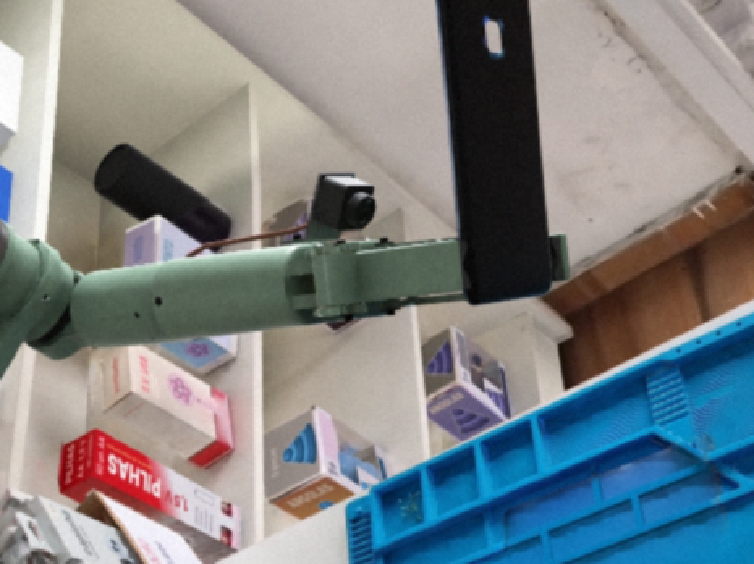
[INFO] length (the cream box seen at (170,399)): 17.7 cm.
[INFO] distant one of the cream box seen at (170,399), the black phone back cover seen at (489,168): The cream box.
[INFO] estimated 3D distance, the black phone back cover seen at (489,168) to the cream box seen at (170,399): 98.9 cm.
